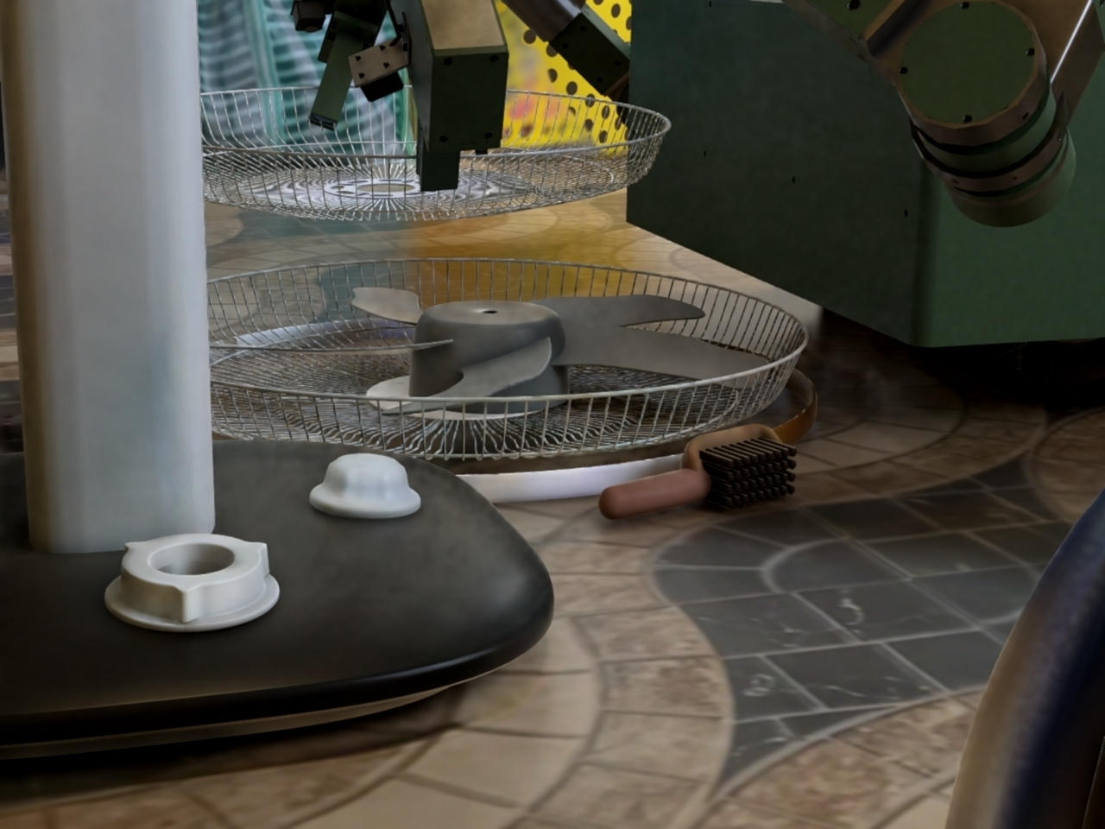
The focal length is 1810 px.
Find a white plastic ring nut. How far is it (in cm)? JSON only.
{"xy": [153, 584], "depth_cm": 67.5}
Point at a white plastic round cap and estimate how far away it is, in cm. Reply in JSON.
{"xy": [346, 496], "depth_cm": 80.4}
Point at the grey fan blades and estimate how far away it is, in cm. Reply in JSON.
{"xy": [584, 336], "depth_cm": 115.9}
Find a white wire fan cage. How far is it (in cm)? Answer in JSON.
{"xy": [292, 192], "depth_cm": 133.2}
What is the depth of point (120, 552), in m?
0.748
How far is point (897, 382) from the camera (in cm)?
124.6
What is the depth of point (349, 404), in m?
1.147
